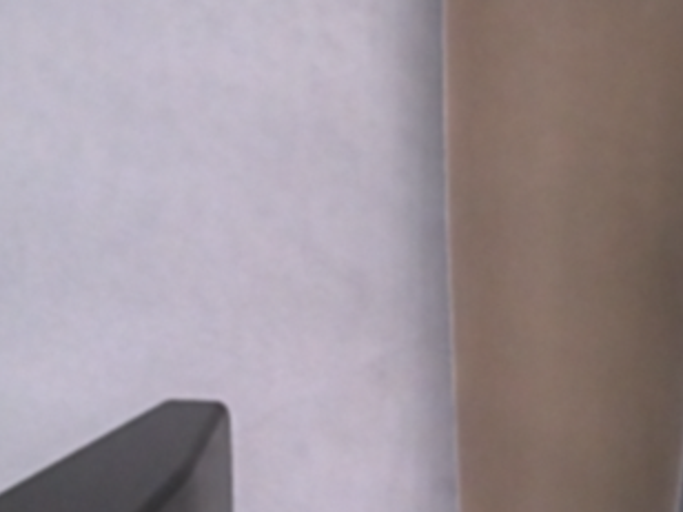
At what distance from the camera does pixel x=675, y=171 appear?
=> roughly 5.2 inches
At what distance from the camera does pixel x=329, y=162 appear?
=> roughly 5.9 inches
At what distance from the camera does pixel x=488, y=58 appear?
=> roughly 5.1 inches
At what distance from the camera does pixel x=291, y=209 appear?
=> roughly 6.0 inches
At what distance from the camera does pixel x=488, y=34 appear?
=> roughly 5.1 inches
At what distance from the camera does pixel x=149, y=380 appear?
=> roughly 6.3 inches
Give me the depth of pixel x=280, y=289.
=> roughly 6.1 inches
